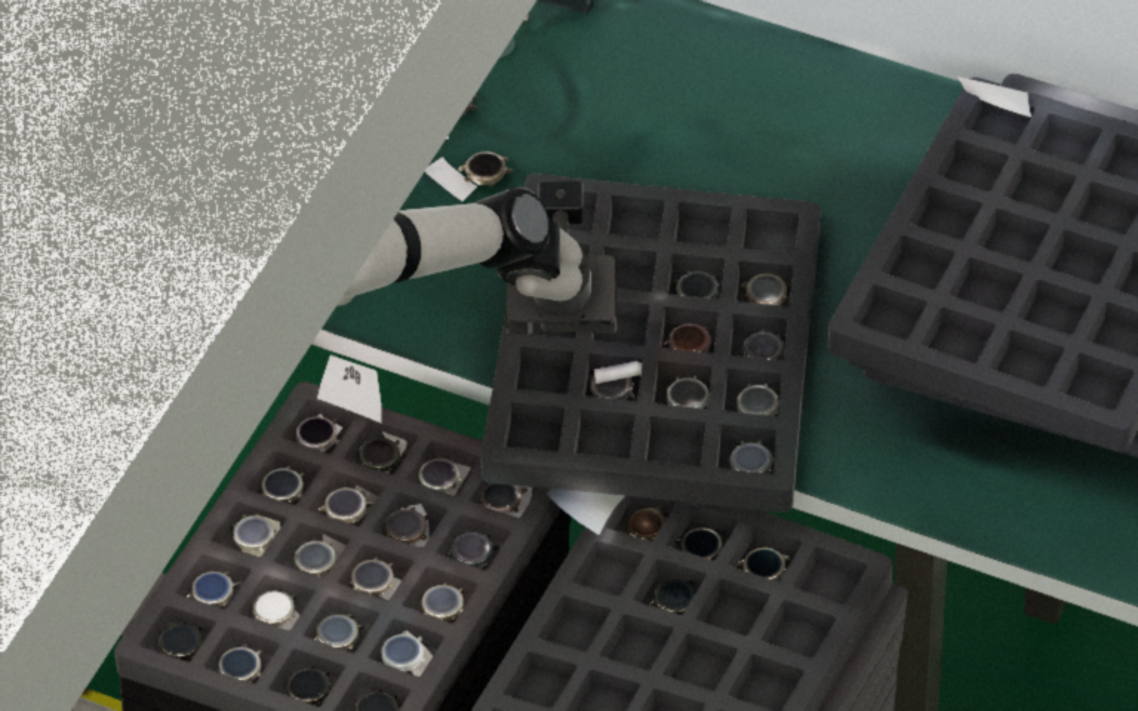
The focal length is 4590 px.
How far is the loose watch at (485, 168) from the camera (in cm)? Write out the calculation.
Real size ≈ 4.9 cm
Endpoints: (463, 165), (511, 172)
Size in pixels = sqrt((511 - 463)^2 + (172 - 165)^2) = 49 px
Distance from the camera = focal length * real size / size in pixels = 4590 * 4.9 / 49 = 459.0 cm
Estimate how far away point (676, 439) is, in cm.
442.3
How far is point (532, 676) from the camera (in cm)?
434.2
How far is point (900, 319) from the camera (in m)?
4.377
